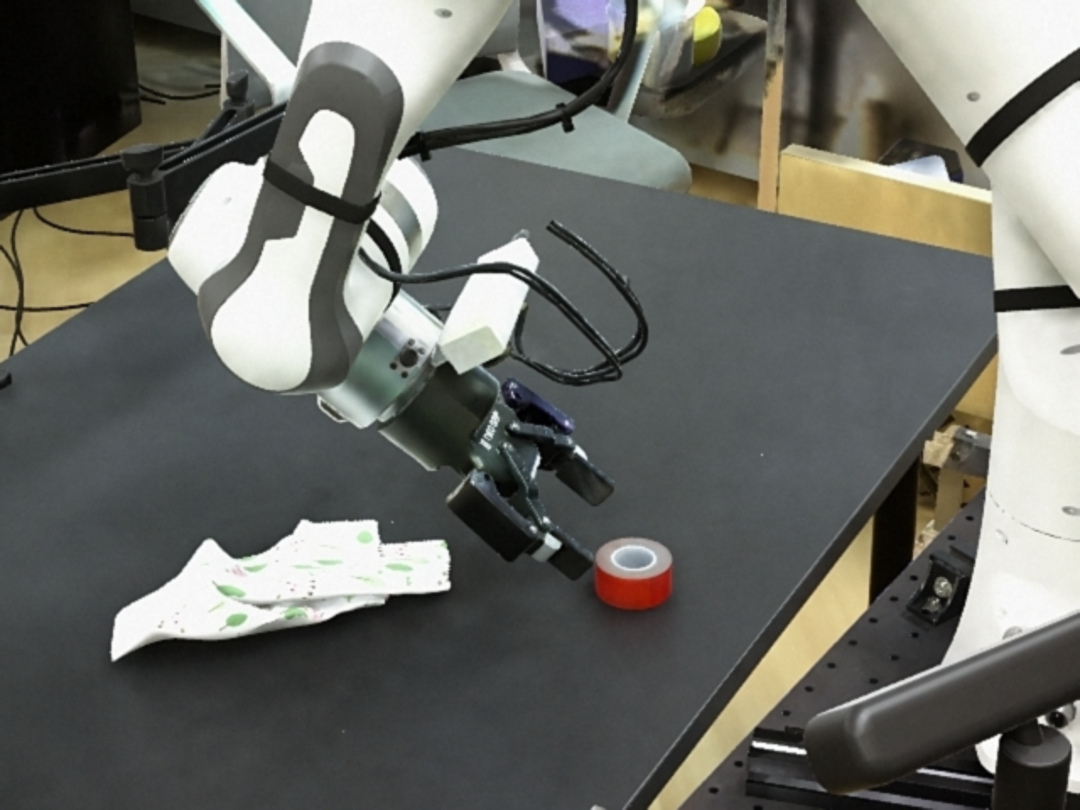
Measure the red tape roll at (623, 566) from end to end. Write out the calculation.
Real span ≈ 5.0 cm
Edges: (596, 573), (671, 573)
Span in pixels = 671 - 596 = 75 px
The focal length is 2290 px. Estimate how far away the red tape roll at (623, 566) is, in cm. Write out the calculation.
Depth = focal length * real span / span in pixels = 2290 * 5.0 / 75 = 152.7 cm
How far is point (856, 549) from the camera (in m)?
2.937
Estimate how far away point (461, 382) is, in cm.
147.6
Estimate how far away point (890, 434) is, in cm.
172.9
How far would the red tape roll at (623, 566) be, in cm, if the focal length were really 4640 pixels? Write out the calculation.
Depth = focal length * real span / span in pixels = 4640 * 5.0 / 75 = 309.3 cm
